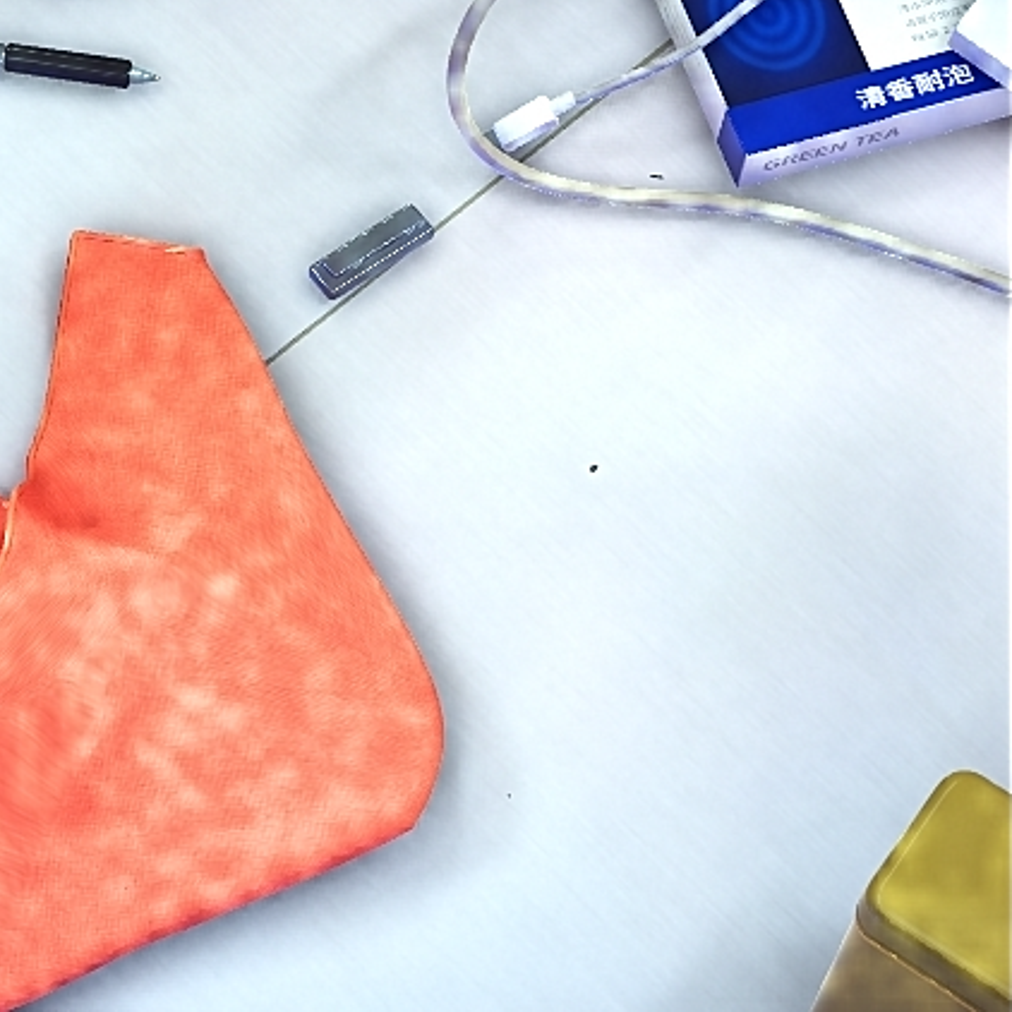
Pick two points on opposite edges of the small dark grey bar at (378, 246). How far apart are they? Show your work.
Real size ≈ 4.3 cm
Opposite edges: (316, 286), (424, 218)
Size in the image = √((424 - 316)² + (286 - 218)²) = 128 px
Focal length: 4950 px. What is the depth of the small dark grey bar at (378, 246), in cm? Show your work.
Distance = focal length · real size / size in the image = 4950 · 4.3 / 128 = 166.3 cm
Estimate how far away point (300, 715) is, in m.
1.519
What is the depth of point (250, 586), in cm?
152.2
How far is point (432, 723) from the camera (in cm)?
153.3
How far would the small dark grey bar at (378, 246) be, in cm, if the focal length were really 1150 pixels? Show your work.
Distance = focal length · real size / size in the image = 1150 · 4.3 / 128 = 38.6 cm
